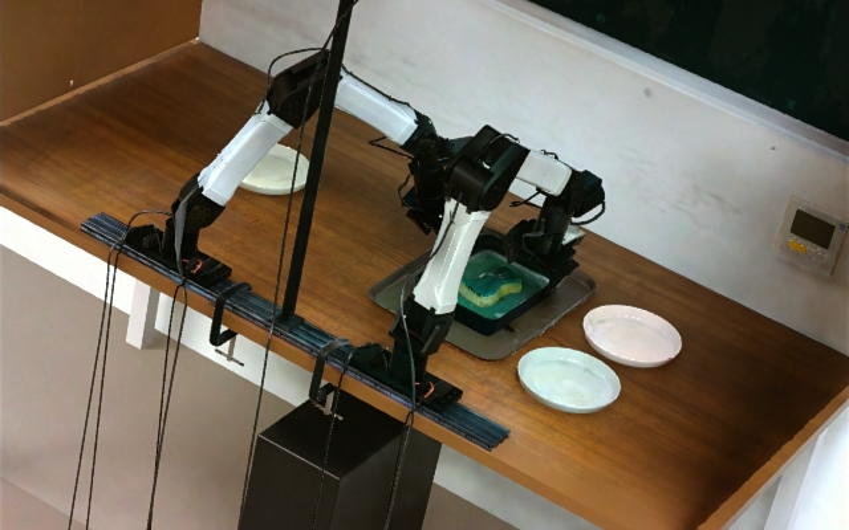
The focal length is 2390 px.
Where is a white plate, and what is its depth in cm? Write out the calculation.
Pixel: (626, 337)
Edges: (583, 320), (679, 352)
Size in the image = sqrt((679 - 583)**2 + (352 - 320)**2) = 101 px
Physical size ~ 18.4 cm
Depth = focal length * physical size / size in the image = 2390 * 18.4 / 101 = 435.4 cm
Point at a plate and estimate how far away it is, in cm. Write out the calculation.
Pixel: (557, 382)
Edges: (517, 368), (619, 393)
Size in the image = sqrt((619 - 517)**2 + (393 - 368)**2) = 105 px
Physical size ~ 18.4 cm
Depth = focal length * physical size / size in the image = 2390 * 18.4 / 105 = 418.8 cm
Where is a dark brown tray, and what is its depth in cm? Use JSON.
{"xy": [514, 334], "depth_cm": 433.0}
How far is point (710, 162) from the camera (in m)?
4.518
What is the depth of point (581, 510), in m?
3.934
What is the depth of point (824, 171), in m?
4.393
